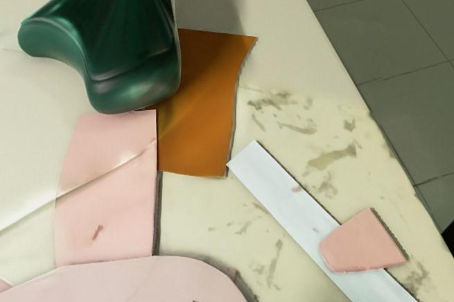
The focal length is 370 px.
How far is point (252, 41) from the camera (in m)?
0.388
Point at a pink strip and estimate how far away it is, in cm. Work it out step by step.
Pixel: (101, 174)
Edges: (57, 188), (155, 188)
Size in the image = 155 − 57 = 98 px
Physical size ≈ 8.2 cm
Distance = focal length × physical size / size in the image = 370 × 8.2 / 98 = 31.0 cm
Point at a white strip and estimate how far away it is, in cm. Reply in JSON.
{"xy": [296, 214], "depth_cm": 30.1}
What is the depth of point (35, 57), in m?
0.369
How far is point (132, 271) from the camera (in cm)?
27.3
